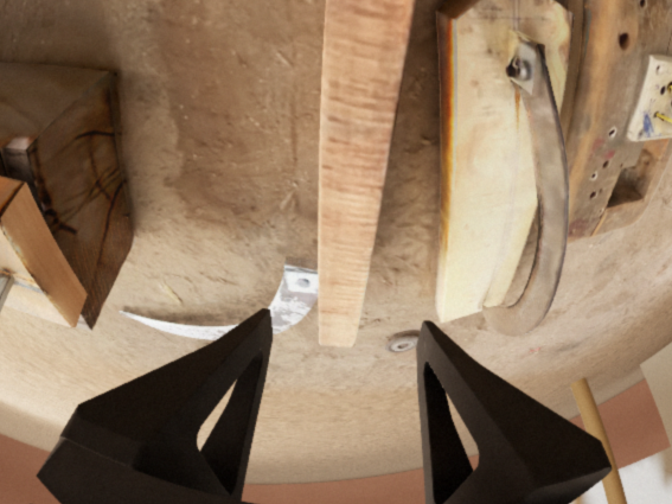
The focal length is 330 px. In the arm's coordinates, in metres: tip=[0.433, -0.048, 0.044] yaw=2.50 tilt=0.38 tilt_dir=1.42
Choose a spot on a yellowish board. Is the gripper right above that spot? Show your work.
Yellowish board: at (492, 40)
Where the gripper would land: (331, 221)
Error right in the image ≈ 0.093 m
Error up in the image ≈ 0.077 m
Image right, in the arm's axes = (cos(yaw), sin(yaw)) = (cos(2.50), sin(2.50)) = (-0.801, 0.598)
Image up, in the arm's axes = (-sin(yaw), cos(yaw)) = (-0.598, -0.801)
Move = error right × image right + error up × image up = 0.093 × (-0.801, 0.598) + 0.077 × (-0.598, -0.801) = (-0.121, -0.006) m
Target = tip + move = (0.433, -0.048) + (-0.121, -0.006) = (0.312, -0.054) m
Length of the move = √((-0.121)² + (-0.006)²) = 0.121 m
Lined up (within 0.02 m)? 0.121 ≥ 0.02, so no
